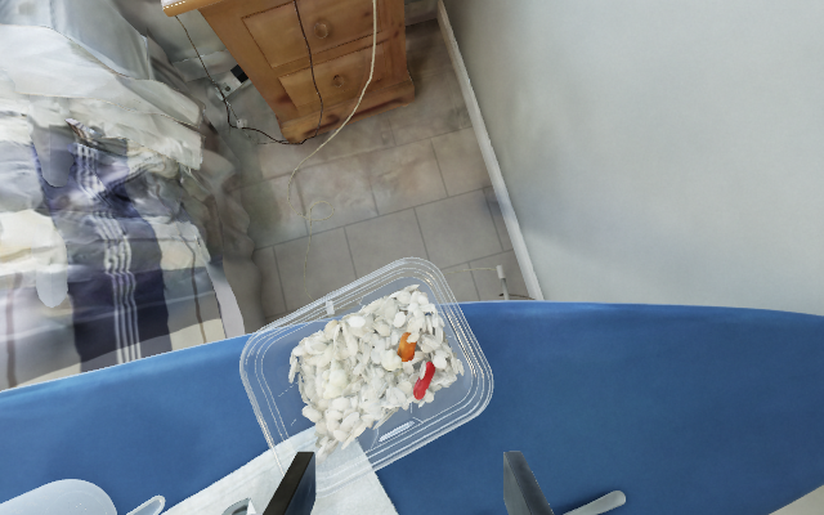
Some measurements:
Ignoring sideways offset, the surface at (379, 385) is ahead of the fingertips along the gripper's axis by 0.12 metres.
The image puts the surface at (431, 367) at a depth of 0.26 metres.
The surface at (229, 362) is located 0.26 metres from the end effector's fingertips.
